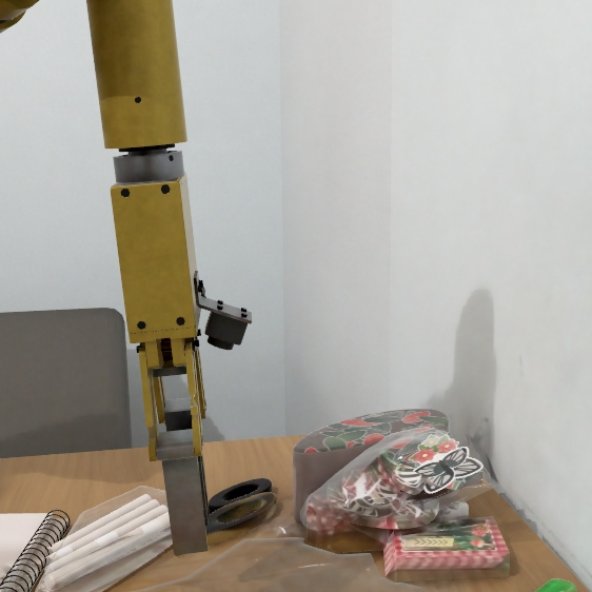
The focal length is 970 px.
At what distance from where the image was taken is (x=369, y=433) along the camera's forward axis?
2.735 feet

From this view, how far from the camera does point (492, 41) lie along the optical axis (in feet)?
2.804

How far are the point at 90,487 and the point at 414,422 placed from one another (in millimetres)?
303

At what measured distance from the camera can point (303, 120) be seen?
180.4 cm

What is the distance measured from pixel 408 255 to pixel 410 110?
0.557 feet

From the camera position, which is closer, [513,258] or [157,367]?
[157,367]

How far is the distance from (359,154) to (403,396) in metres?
0.372

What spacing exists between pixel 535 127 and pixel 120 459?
1.669 ft

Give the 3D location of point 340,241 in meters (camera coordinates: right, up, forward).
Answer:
(0.070, 0.085, 1.528)

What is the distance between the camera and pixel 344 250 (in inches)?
59.07

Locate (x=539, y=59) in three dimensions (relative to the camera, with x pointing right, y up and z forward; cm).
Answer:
(19.1, 18.6, 75.7)

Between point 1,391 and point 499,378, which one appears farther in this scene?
point 1,391

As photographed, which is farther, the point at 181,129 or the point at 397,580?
the point at 397,580

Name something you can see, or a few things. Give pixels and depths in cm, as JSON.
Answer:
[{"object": "clear plastic bag", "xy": [64, 586], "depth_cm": 69.2}, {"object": "red gingham box", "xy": [423, 551], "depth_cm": 72.4}]

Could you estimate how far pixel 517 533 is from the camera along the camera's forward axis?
788 millimetres

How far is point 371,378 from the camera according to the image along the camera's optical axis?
136.6cm

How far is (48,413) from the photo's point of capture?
1.243 m

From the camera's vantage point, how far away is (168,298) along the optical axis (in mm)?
579
